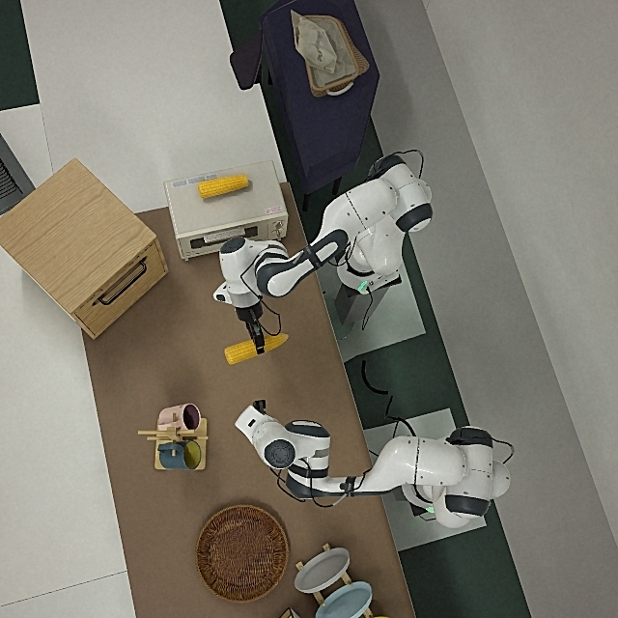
What's the camera depth reading for the blue mug seen at 183,450? Report lengths in feet. Digits only. Answer: 6.5
What's the camera depth reading for the brown wicker basket seen at 232,547? Report lengths in feet. Digits only. Answer: 7.0
What's the camera depth reading for the light grey plate seen at 337,557? Report lengths in feet. Digits only. Answer: 6.8
What's the camera depth reading for the cloth bag seen at 314,52? Report lengths in feet. Digits only. Answer: 9.0
What's the camera depth reading for the wooden drawer cabinet seen at 75,231? Report lengths in feet. Digits only. Answer: 6.6
What's the camera depth reading for pixel 85,593? Report lengths in feet. Digits only. Answer: 6.8
Estimate the camera's range to pixel 266,416. Report lengths in feet. Digits only. Answer: 5.7
Kindly provide the distance between the brown wicker basket seen at 232,547 and the light grey plate seen at 337,557. Report lengths in feet. Digits only. Answer: 1.1
